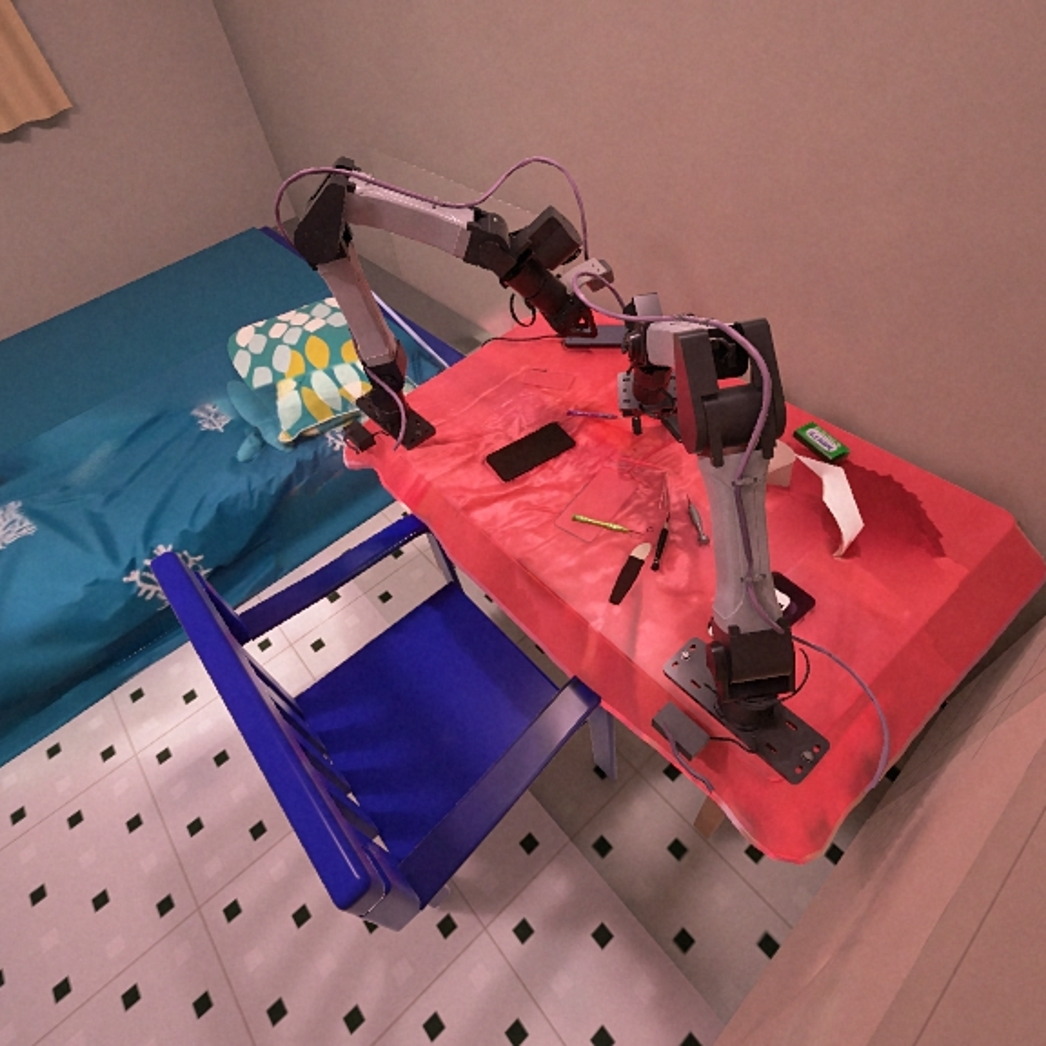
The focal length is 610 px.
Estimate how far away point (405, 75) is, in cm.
148.3
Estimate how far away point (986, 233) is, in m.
0.765
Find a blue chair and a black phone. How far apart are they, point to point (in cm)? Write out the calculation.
Blue chair: at (454, 745), depth: about 106.3 cm
Black phone: at (523, 462), depth: about 111.2 cm
Difference across the image: about 51.7 cm
Depth difference = 111.2 - 106.3 = 4.9 cm
Total distance = sqrt(difference across the image^2 + depth difference^2) = sqrt(51.7^2 + 4.9^2) = 51.9 cm
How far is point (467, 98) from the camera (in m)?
1.362
